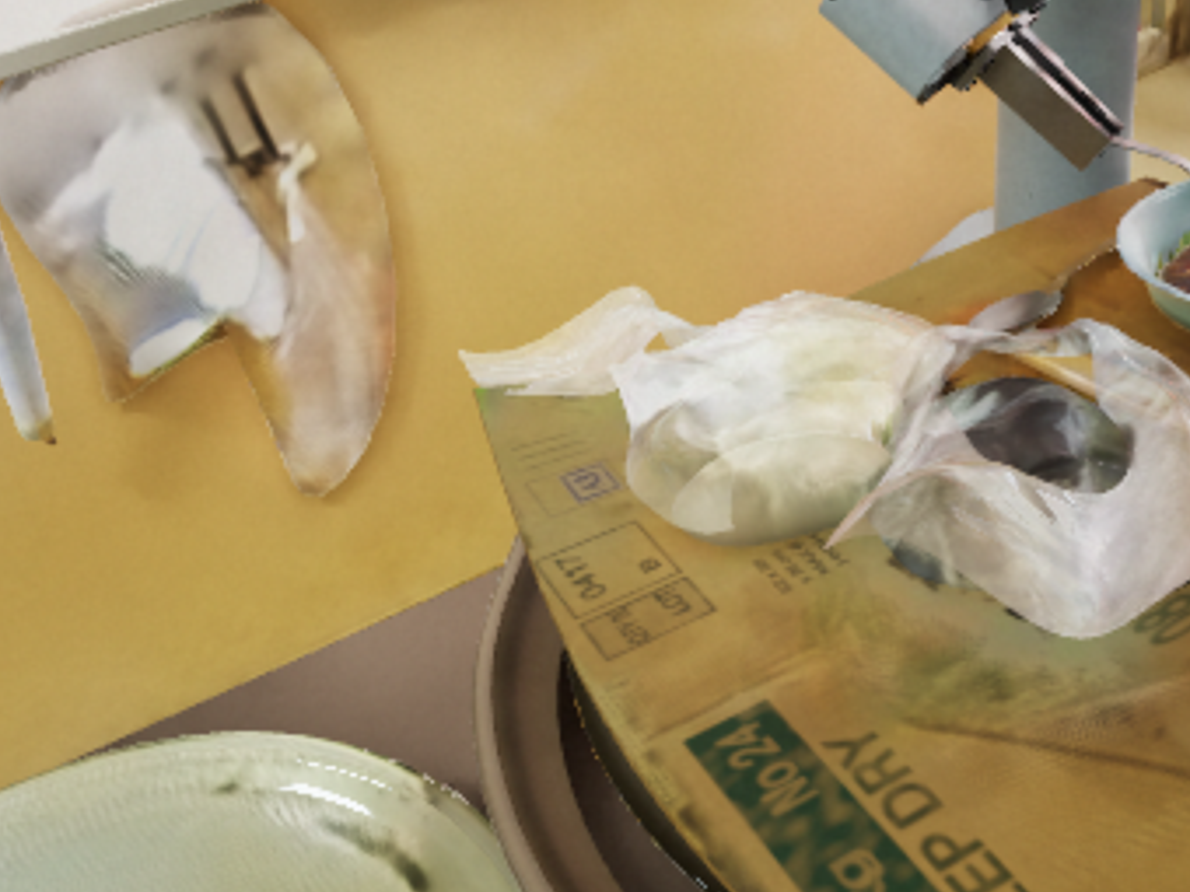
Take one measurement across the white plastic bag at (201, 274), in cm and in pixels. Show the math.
True span ~ 36.6 cm
Edges: (77, 314), (385, 216)
Apparent span = sqrt((385 - 77)**2 + (314 - 216)**2) = 323 px
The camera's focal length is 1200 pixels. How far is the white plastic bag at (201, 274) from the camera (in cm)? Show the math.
Depth = focal length * true span / apparent span = 1200 * 36.6 / 323 = 136.0 cm
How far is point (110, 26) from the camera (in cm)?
122.5
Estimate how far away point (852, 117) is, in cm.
176.7
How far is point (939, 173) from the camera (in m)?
1.893
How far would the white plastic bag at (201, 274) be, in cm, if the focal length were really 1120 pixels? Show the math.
Depth = focal length * true span / apparent span = 1120 * 36.6 / 323 = 126.9 cm
